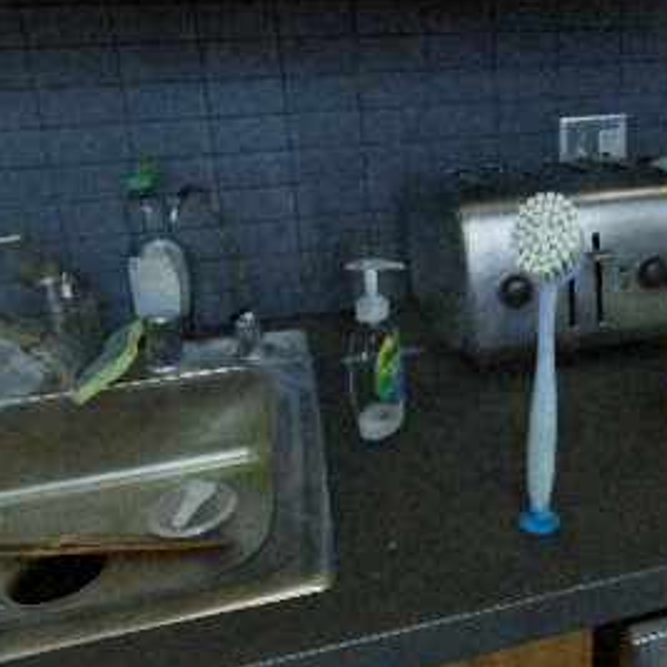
I'm trying to tell which is farther from the camera, the spot at x=68, y=116 or the spot at x=550, y=643.
The spot at x=68, y=116
Let me know the depth of the spot at x=468, y=228.
Approx. 27.3 in
Looking at this photo, is the spot at x=278, y=563 or the spot at x=505, y=36 farther from where the picture was taken?
The spot at x=505, y=36
